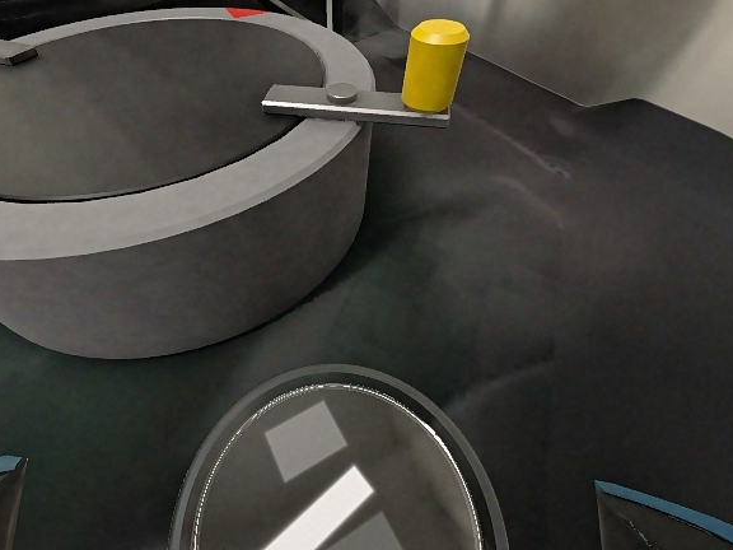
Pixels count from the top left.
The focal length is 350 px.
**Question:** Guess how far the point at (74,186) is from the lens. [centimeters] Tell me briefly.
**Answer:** Estimated at 9.9 cm.

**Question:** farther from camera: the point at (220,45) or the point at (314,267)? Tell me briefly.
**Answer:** Looks like the point at (220,45).

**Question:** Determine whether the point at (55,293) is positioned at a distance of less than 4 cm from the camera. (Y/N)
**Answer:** N

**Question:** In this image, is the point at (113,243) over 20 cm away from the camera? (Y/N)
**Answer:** N

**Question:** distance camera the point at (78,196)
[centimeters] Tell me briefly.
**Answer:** Depth: 9.7 cm.

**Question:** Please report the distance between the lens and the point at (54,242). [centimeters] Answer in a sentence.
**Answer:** The camera is 8.4 cm from the point at (54,242).

